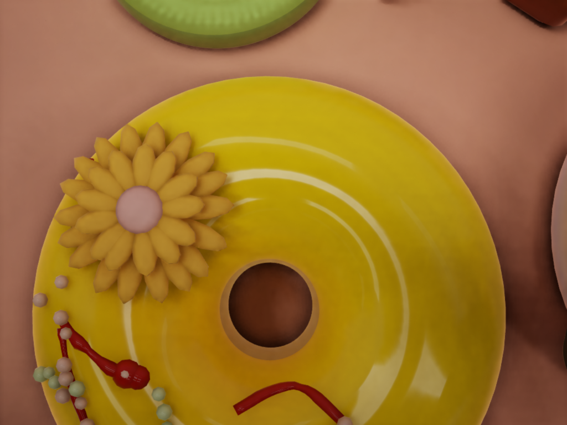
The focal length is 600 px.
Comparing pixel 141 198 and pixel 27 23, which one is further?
pixel 27 23

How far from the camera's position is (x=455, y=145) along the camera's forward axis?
0.351 feet

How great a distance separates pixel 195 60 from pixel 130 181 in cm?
4.3

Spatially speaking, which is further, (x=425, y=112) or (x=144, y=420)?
(x=425, y=112)

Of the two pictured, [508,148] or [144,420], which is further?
[508,148]

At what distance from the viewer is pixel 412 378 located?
7.2 centimetres

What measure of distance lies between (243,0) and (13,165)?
0.164 feet

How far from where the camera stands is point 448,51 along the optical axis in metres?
0.108

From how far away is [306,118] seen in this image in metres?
0.076

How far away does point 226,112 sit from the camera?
0.077 metres

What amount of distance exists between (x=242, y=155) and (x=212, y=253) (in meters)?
0.013

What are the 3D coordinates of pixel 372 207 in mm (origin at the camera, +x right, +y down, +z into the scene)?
(11, -1, 74)

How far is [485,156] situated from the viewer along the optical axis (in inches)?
4.20

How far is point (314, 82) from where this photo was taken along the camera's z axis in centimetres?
8.2

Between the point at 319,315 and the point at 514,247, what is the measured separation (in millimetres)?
43

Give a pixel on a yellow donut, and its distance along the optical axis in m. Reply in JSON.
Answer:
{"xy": [389, 324], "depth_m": 0.074}

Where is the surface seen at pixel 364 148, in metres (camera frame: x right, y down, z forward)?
(0.010, -0.008, 0.076)

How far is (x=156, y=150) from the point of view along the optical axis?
0.243ft
